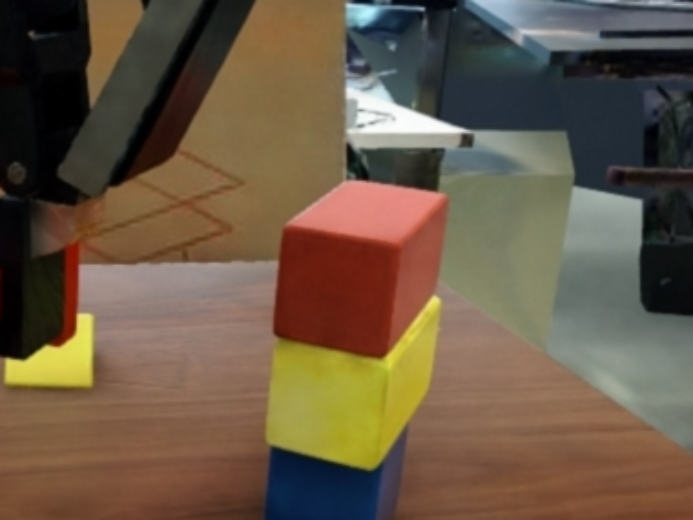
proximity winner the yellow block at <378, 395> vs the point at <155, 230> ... The yellow block at <378, 395>.
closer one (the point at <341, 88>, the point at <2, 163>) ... The point at <2, 163>.
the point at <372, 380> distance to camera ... 0.296 m.
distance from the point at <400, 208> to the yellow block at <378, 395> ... 0.051 m.
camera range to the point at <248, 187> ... 0.587 m.
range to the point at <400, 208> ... 0.319 m.
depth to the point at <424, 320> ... 0.329 m.
